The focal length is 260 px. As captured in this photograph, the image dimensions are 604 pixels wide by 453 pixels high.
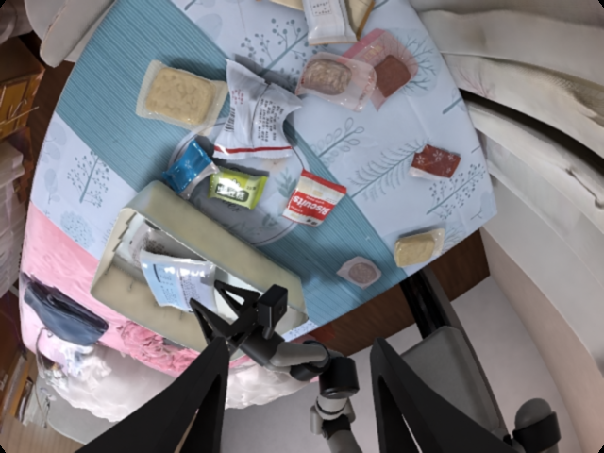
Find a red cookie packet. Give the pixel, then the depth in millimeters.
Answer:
[302, 207], 372 millimeters

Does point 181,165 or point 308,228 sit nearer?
point 181,165

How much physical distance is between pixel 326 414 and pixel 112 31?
75.9cm

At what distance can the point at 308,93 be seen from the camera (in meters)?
0.28

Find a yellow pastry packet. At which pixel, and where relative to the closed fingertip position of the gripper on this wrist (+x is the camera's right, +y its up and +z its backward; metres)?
(178, 99), offset (-0.139, 0.194, -0.147)

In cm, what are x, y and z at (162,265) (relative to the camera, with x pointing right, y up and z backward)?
(-21.6, -6.1, -35.6)

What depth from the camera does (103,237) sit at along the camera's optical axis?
37.6cm

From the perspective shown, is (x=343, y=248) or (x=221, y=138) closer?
(x=221, y=138)

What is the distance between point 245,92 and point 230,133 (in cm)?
5.1

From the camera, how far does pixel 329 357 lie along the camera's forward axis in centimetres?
36.6

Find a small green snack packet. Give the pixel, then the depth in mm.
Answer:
(228, 187), 329 mm

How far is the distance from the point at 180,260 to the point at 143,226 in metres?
0.08

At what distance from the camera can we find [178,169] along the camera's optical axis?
1.002 ft

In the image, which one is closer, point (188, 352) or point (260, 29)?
point (260, 29)

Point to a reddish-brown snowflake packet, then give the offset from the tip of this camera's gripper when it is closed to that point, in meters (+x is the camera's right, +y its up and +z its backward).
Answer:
(431, 166), offset (0.195, 0.139, -0.247)

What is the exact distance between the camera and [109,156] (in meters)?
0.29

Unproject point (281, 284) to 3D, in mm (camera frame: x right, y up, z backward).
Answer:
(-32, -92, -398)

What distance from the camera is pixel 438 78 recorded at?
0.27 m

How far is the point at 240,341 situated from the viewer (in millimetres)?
311

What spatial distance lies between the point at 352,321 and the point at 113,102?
6.300ft

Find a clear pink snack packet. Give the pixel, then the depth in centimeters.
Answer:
(389, 51), 24.5 centimeters

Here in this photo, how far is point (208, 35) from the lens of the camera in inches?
8.93

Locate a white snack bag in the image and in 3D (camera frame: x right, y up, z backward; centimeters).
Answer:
[252, 113], at (-5.1, 11.6, -24.5)
